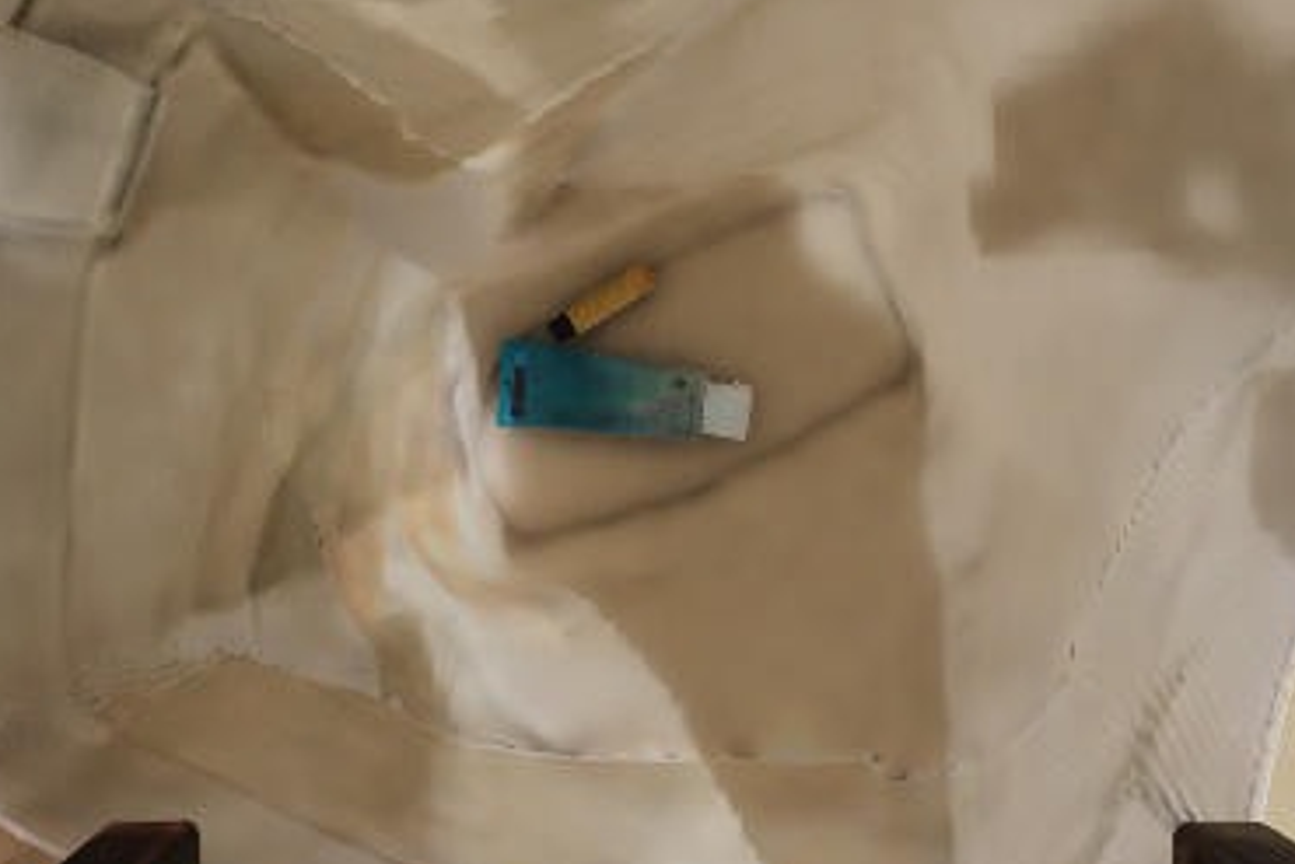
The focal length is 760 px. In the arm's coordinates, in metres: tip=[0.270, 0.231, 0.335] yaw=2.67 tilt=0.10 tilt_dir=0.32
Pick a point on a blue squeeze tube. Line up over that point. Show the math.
Blue squeeze tube: pixel (544, 393)
Going straight down, the gripper lands at: (654, 438)
Offset right in the image ~ -0.065 m
Offset up in the image ~ 0.028 m
Image right, in the arm's axes = (cos(yaw), sin(yaw)) = (cos(2.67), sin(2.67)) = (-0.891, 0.454)
Image up, in the arm's axes = (-sin(yaw), cos(yaw)) = (-0.454, -0.891)
Move = offset right * image right + offset up * image up = -0.065 * (-0.891, 0.454) + 0.028 * (-0.454, -0.891) = (0.045, -0.054) m
New position = tip + move = (0.270, 0.231) + (0.045, -0.054) = (0.315, 0.177) m
Length of the move = sqrt(0.045**2 + (-0.054)**2) = 0.070 m
Lined up already (within 0.02 m)? 0.070 >= 0.02, so no
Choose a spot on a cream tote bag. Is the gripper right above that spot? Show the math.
Cream tote bag: pixel (841, 743)
Going straight down, the gripper lands at: (654, 438)
Offset right in the image ~ 0.063 m
Offset up in the image ~ -0.080 m
Image right, in the arm's axes = (cos(yaw), sin(yaw)) = (cos(2.67), sin(2.67)) = (-0.891, 0.454)
Image up, in the arm's axes = (-sin(yaw), cos(yaw)) = (-0.454, -0.891)
Move = offset right * image right + offset up * image up = 0.063 * (-0.891, 0.454) + (-0.080) * (-0.454, -0.891) = (-0.020, 0.100) m
New position = tip + move = (0.270, 0.231) + (-0.020, 0.100) = (0.250, 0.331) m
Length of the move = sqrt((-0.020)**2 + 0.100**2) = 0.102 m
Lined up (within 0.02 m)? 0.102 >= 0.02, so no
